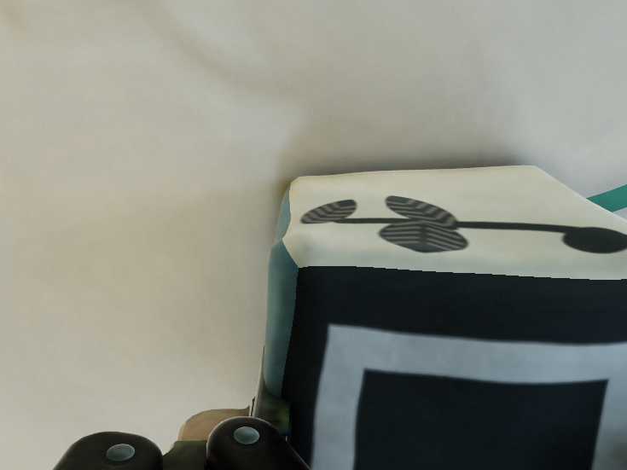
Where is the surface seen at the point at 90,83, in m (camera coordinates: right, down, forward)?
(-0.059, -0.040, 0.195)

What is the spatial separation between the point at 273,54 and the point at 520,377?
0.11 meters

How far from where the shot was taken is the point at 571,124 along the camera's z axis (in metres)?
0.20

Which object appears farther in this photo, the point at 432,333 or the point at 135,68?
the point at 135,68

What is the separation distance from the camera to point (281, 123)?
19.8cm

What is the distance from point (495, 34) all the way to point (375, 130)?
1.57 inches

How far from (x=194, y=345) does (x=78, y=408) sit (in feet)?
0.14

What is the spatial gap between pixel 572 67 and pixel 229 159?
0.10 meters

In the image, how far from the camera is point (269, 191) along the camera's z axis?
20.4 centimetres

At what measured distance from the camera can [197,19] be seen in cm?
19.1

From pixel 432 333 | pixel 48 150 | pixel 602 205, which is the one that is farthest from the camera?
pixel 48 150

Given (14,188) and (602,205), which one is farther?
(14,188)

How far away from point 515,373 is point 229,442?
4.9 cm

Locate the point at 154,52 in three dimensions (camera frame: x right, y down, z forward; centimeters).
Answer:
(-4.2, -4.8, 19.3)

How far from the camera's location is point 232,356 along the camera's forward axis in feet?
0.71

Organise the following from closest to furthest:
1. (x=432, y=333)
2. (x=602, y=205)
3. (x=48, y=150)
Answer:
1. (x=432, y=333)
2. (x=602, y=205)
3. (x=48, y=150)

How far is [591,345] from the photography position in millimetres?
124

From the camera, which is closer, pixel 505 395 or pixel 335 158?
pixel 505 395

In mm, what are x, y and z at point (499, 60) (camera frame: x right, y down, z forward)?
(49, -46, 194)

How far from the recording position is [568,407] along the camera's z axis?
12.8cm

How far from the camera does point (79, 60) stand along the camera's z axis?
0.19m

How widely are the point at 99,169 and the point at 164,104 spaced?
2.6 cm

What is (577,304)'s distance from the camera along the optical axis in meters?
0.12
